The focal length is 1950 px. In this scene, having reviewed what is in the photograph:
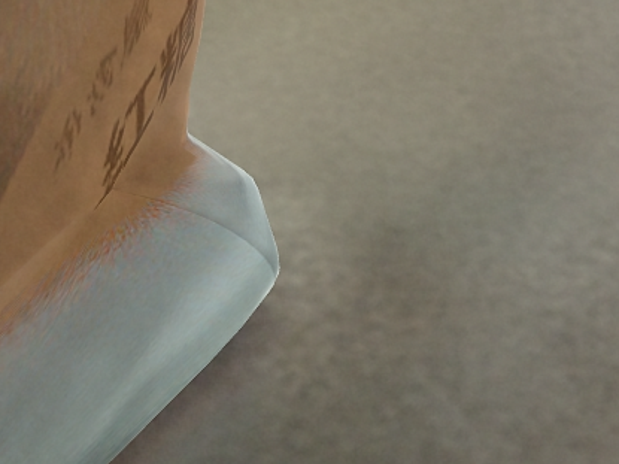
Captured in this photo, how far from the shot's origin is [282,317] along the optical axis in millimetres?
429

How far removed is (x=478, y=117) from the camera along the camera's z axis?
18.83 inches

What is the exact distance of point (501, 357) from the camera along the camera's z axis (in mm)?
429

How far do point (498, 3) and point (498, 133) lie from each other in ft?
0.155

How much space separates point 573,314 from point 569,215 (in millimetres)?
30

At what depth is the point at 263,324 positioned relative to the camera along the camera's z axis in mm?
427

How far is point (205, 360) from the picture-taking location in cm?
40.2

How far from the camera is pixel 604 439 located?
41.7cm

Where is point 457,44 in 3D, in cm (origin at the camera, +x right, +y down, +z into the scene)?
(3.7, -4.7, 49.5)

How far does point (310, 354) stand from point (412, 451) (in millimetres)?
32

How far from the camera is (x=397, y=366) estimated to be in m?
0.424

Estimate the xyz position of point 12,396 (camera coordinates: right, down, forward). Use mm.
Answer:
(-55, 30, 355)

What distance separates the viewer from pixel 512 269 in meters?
0.446

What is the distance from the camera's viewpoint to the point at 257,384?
416mm

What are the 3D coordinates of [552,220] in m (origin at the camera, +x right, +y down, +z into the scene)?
(0.056, -0.003, 0.458)

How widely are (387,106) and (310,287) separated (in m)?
0.062
